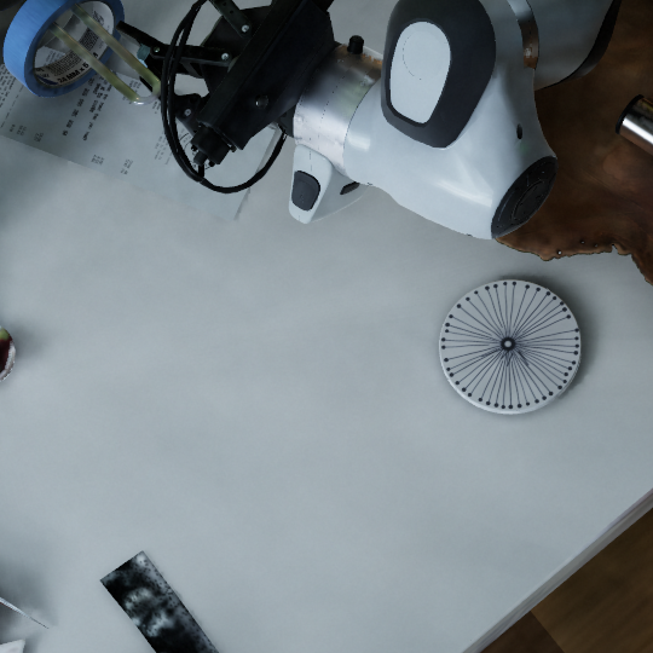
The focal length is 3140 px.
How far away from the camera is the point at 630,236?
7.386 ft

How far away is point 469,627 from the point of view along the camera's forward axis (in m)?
2.193

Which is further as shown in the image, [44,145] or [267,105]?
[44,145]

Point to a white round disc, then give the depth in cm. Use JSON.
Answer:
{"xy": [507, 333], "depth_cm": 226.6}

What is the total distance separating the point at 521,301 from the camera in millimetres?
2274

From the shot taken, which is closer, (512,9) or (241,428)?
(512,9)

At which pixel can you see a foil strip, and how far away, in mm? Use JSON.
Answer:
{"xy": [184, 639], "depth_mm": 2203}

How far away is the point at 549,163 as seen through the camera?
2.140 metres

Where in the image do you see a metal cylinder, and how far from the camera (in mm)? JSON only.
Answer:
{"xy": [641, 123], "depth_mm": 2285}

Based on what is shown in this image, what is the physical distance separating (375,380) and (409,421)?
4.0cm

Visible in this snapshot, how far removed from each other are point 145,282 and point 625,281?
0.351 metres

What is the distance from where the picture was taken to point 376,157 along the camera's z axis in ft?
7.117

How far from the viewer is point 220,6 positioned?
227.0 centimetres

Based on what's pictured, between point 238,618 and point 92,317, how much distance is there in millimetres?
257

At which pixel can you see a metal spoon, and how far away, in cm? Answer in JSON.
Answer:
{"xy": [0, 357], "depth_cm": 229.1}

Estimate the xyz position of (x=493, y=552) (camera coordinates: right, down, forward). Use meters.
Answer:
(0.118, 0.159, 2.213)

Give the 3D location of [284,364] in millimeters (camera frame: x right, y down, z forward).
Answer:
(-30, 28, 2278)

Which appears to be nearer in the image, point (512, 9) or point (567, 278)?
point (512, 9)

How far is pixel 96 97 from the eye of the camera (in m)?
2.368

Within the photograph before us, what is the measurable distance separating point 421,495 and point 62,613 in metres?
0.267

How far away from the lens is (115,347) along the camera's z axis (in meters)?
2.292
